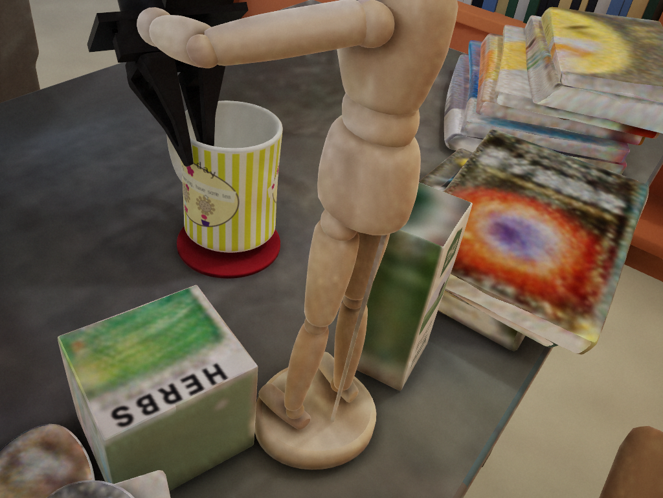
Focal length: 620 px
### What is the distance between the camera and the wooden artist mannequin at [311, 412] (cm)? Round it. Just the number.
38

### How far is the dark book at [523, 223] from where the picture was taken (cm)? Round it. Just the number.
51

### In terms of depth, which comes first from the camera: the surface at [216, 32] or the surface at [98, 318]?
surface at [216, 32]

